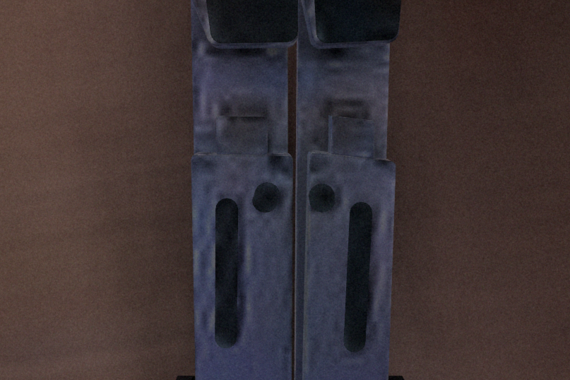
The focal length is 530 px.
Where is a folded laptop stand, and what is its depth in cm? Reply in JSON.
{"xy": [253, 269], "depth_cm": 15.7}
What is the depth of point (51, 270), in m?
0.229
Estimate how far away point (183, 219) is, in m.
0.226
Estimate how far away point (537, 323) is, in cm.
22.9
